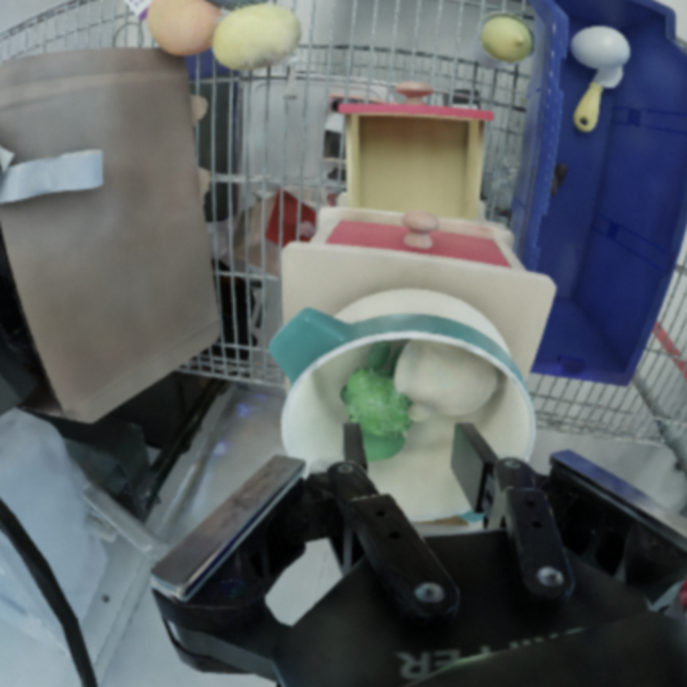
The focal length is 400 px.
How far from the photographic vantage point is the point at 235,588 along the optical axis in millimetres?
67

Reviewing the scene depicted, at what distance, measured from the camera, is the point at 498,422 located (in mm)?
226

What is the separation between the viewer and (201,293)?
462 millimetres

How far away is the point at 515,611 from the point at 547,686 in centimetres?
4.2

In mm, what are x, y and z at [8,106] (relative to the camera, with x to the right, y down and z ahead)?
(-262, -200, 207)

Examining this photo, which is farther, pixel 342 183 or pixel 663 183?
pixel 342 183

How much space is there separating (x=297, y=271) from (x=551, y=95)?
0.690 feet

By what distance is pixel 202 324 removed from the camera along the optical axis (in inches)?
18.80

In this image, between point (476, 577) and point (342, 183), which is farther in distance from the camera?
point (342, 183)

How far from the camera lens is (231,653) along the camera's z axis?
0.202ft

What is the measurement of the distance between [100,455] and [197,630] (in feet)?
2.795

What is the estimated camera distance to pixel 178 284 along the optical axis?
1.404 feet

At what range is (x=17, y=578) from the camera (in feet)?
1.355

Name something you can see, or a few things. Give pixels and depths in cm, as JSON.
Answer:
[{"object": "red drawer box", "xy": [394, 139], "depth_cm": 35.4}, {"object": "white egg", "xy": [588, 52], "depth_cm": 25.2}, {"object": "plush eggs", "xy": [238, 41], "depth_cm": 28.5}, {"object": "white strap", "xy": [90, 166], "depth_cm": 26.0}]

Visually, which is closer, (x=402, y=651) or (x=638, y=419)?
(x=402, y=651)

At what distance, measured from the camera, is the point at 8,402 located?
29.2 cm

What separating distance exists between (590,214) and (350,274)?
0.315 metres

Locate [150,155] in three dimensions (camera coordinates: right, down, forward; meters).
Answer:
(-0.191, -0.194, 0.348)
